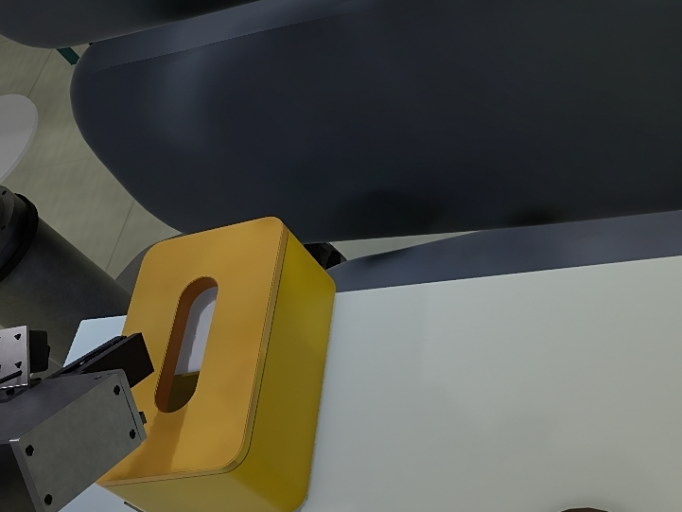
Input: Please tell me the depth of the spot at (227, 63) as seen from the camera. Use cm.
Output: 98.9 cm
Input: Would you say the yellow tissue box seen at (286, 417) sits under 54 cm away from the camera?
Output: No
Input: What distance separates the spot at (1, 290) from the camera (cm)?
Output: 110.5 cm
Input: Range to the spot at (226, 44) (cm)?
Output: 97.7 cm
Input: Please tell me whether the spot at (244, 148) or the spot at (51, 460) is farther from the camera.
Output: The spot at (244, 148)
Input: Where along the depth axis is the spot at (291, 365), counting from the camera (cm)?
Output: 70.8 cm
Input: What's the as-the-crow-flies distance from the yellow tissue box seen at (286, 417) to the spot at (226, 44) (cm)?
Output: 45.1 cm
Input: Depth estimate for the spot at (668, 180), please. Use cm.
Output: 93.5 cm
